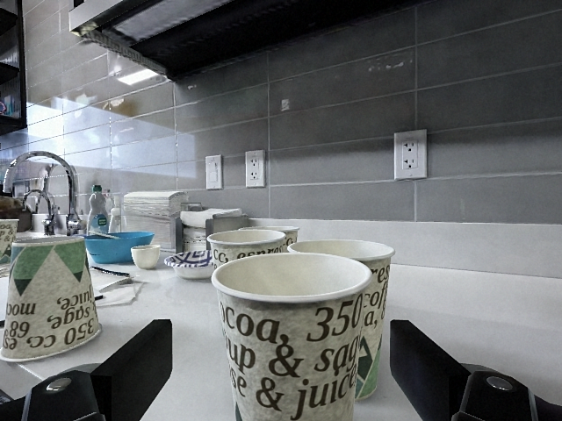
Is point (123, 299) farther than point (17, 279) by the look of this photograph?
Yes

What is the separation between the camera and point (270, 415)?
0.12 metres

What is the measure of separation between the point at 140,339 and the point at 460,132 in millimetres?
705

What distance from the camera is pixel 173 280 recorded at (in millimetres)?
535

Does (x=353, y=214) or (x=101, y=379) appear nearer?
(x=101, y=379)

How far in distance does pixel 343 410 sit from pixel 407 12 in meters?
0.80

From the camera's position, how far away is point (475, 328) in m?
0.32

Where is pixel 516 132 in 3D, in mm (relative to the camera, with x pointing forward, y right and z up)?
(548, 482, 161)

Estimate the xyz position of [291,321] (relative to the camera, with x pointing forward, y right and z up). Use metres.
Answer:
(0.114, 0.004, -0.047)

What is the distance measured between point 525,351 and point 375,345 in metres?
0.19

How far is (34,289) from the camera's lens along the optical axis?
10.57 inches

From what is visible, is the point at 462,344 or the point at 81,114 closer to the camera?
the point at 462,344

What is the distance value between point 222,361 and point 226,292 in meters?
0.18

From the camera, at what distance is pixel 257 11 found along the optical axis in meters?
0.67

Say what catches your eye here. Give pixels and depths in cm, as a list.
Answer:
- square napkin (195, 216): 73.4 cm
- paper towel (115, 294): 44.8 cm
- coffee cup (263, 312): 11.5 cm
- folded paper towels (150, 193): 92.3 cm

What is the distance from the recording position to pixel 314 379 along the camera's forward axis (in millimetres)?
119

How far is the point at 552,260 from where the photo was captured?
0.52 m

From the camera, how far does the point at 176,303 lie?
0.41 meters
